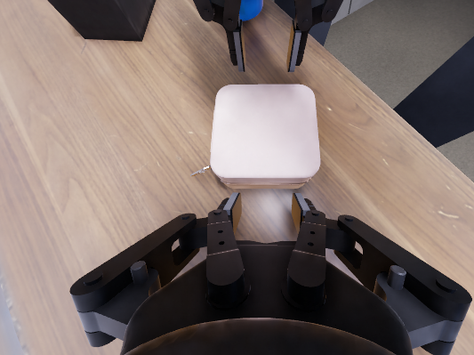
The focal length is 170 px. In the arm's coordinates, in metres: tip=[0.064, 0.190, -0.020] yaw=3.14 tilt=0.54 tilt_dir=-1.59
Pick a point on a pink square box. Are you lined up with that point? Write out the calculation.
Pink square box: pixel (267, 136)
Where the gripper would land: (266, 208)
Error right in the picture: about 0.000 m
Error up in the picture: about 0.060 m
Picture right, in the arm's axes = (cos(yaw), sin(yaw)) = (cos(3.14), sin(3.14)) = (-1.000, 0.002)
Picture up, in the arm's axes = (-sin(yaw), cos(yaw)) = (-0.002, -1.000)
Move = error right * picture right + error up * picture up = 0.000 * (-1.000, 0.002) + 0.060 * (-0.002, -1.000) = (0.000, -0.060) m
Goal = tip + move = (0.064, 0.190) + (0.000, -0.060) = (0.064, 0.130) m
Distance to move = sqrt(0.000^2 + (-0.060)^2) = 0.060 m
Lined up (within 0.02 m)? 0.060 >= 0.02, so no
